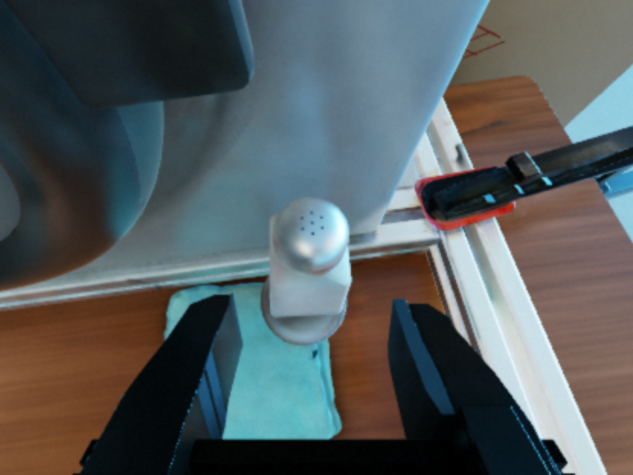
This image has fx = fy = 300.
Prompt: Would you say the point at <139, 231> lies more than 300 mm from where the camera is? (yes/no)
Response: No.

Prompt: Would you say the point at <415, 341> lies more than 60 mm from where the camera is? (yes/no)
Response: Yes.

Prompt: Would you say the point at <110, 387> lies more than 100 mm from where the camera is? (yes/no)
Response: Yes.

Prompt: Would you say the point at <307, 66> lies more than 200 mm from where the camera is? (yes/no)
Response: No.

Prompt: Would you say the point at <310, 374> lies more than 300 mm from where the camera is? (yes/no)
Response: No.

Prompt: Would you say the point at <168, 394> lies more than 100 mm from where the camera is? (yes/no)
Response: No.

